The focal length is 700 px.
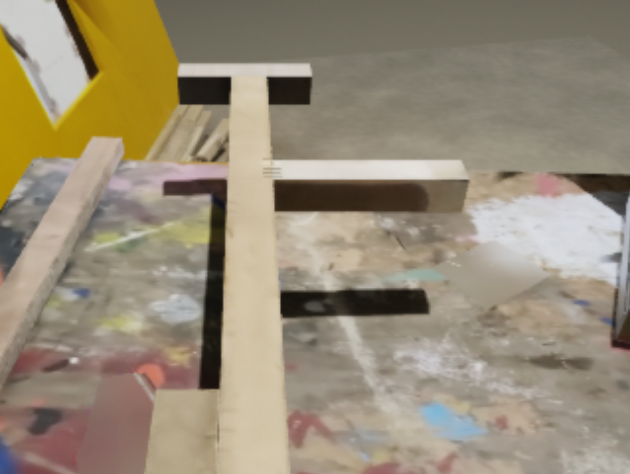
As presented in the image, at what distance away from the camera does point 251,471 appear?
0.22 m

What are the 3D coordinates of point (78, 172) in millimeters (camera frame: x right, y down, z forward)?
(-180, -49, 529)

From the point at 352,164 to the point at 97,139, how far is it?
26.7 cm

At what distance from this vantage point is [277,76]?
19.69 inches

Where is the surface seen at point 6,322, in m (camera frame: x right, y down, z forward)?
(-0.177, 0.048, 0.384)

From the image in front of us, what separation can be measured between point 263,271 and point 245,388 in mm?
73

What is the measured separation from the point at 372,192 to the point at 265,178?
5.8cm

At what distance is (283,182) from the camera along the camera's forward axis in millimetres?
384

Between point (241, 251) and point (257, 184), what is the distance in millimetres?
62

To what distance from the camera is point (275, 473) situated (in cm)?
22.2

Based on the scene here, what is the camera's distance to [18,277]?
1.377ft

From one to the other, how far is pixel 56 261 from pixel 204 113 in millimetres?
1503

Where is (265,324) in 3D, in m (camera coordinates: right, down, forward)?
(-0.021, 0.036, 0.284)

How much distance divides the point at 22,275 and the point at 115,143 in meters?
0.18

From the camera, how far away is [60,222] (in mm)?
472

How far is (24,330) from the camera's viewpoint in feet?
1.28

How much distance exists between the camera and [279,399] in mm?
250

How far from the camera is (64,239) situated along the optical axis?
45.5 cm
